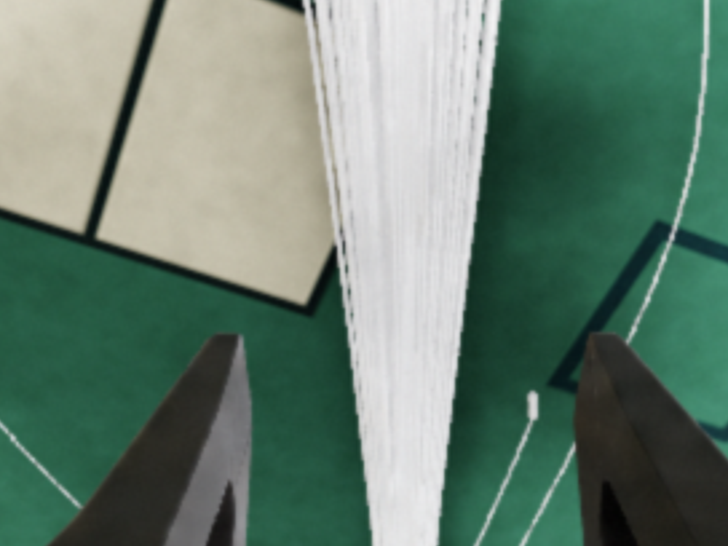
**Can you tell if the spot at pixel <212, 103> is more than 60 millimetres away from the camera? Return a boolean.**
true

**What is the distance between the camera and the spot at pixel <697, 108>?**
approximately 126 millimetres

**Range to the spot at pixel <630, 277>?**
approximately 141 millimetres

**Who is nearer to the camera, the spot at pixel <394, 523> or the spot at pixel <78, 533>?**
the spot at pixel <78, 533>

**What depth would a depth sensor at the camera report for the spot at pixel <132, 156>?**
approximately 132 millimetres

**Estimate how far from the lens the spot at pixel <453, 38> is.**
approximately 118 millimetres

